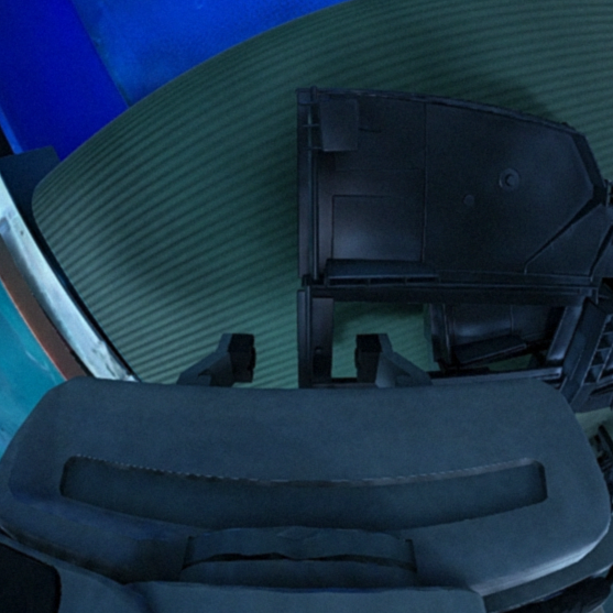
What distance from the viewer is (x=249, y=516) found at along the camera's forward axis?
0.251 feet

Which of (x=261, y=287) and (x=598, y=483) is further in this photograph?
(x=261, y=287)

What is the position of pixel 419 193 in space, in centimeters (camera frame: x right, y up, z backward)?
(4.3, 4.3, -12.3)

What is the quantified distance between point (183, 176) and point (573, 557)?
0.774 ft

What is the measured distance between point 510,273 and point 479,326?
5.7 centimetres

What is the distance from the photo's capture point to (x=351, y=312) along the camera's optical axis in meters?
0.222

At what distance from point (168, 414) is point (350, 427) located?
2.26 inches

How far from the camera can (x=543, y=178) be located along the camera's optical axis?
0.373ft

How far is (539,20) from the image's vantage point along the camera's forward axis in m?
0.125

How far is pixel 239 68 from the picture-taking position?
0.509ft

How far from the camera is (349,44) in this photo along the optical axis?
146 mm

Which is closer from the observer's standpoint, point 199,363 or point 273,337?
point 199,363

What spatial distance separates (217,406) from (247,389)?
13 mm

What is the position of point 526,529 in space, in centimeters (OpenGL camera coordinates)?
(5.6, -5.7, -6.3)

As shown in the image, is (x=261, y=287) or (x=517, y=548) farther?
(x=261, y=287)

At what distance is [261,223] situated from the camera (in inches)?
7.71

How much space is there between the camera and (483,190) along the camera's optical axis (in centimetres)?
11.8
